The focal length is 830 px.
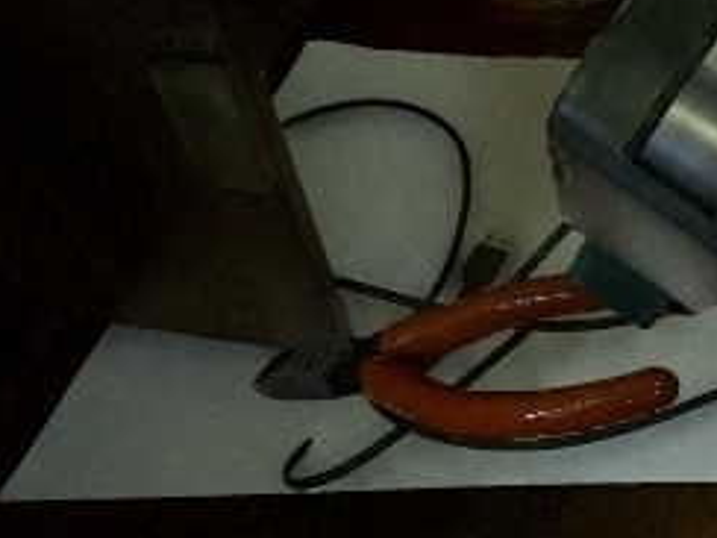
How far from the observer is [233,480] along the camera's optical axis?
1.023 feet

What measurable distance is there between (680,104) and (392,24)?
0.47m

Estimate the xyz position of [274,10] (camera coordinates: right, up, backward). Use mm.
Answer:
(-44, 153, -546)

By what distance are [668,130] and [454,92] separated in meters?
0.39

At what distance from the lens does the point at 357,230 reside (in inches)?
15.52

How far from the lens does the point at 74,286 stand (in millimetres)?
365

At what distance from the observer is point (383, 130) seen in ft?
1.46

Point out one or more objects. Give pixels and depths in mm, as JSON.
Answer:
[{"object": "pliers", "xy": [486, 413], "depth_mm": 167}]

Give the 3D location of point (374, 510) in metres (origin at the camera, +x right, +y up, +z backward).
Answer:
(0.007, -0.085, -0.291)

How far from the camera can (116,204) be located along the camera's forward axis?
12.37 inches

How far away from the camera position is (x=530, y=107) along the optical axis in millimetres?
434

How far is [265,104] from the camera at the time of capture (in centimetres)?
26.2

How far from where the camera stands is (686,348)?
30.7 cm
